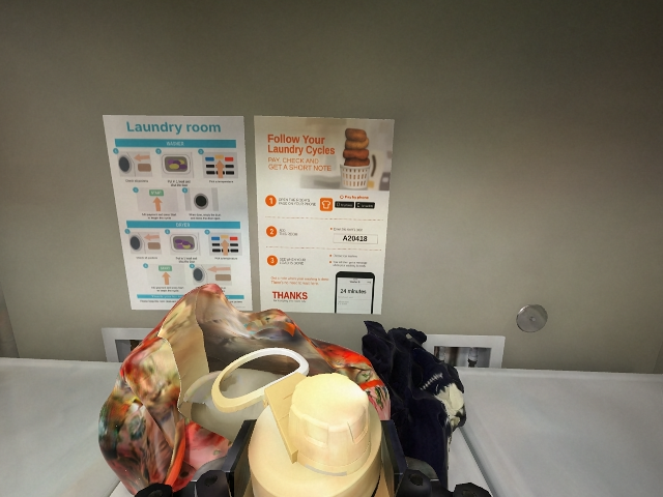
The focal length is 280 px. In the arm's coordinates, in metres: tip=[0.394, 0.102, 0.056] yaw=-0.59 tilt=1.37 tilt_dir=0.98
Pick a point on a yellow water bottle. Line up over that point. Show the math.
Yellow water bottle: pixel (232, 407)
Spot straight below the gripper: (319, 446)
Gap right in the picture ≈ -0.055 m
Gap up in the picture ≈ 0.014 m
Picture right, in the arm's axes = (cos(yaw), sin(yaw)) = (cos(-0.59), sin(-0.59)) = (0.831, -0.556)
Picture up, in the arm's axes = (-sin(yaw), cos(yaw)) = (0.556, 0.831)
Move = gap right × picture right + gap up × picture up = -0.055 × (0.831, -0.556) + 0.014 × (0.556, 0.831) = (-0.038, 0.042) m
Goal = tip + move = (0.394, 0.102) + (-0.038, 0.042) = (0.356, 0.144) m
Distance to move = √((-0.038)² + 0.042²) = 0.057 m
Lined up before moving (within 0.02 m)? 0.057 ≥ 0.02, so no
